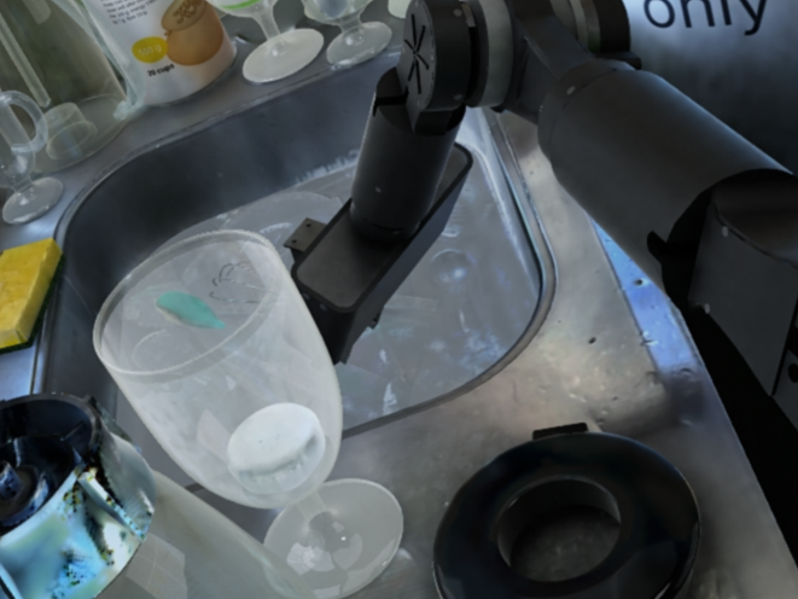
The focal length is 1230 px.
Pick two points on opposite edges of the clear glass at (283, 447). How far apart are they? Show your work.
True size ≈ 20.0 cm
Edges: (154, 254), (371, 580)
Size in the image = sqrt((371 - 154)^2 + (580 - 254)^2) = 392 px
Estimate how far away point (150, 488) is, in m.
0.455
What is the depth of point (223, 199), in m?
1.089
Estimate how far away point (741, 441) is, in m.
1.269
